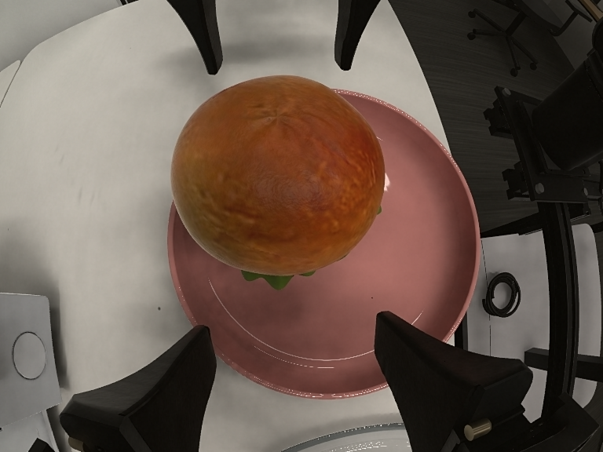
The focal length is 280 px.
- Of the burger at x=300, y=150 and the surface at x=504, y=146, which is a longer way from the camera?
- the surface at x=504, y=146
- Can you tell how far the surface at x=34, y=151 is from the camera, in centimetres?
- 20.2cm
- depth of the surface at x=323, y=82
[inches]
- 8.9in
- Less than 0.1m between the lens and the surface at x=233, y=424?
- no
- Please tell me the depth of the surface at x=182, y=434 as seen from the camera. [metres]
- 0.065m
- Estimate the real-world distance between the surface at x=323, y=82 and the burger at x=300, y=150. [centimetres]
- 16.8cm
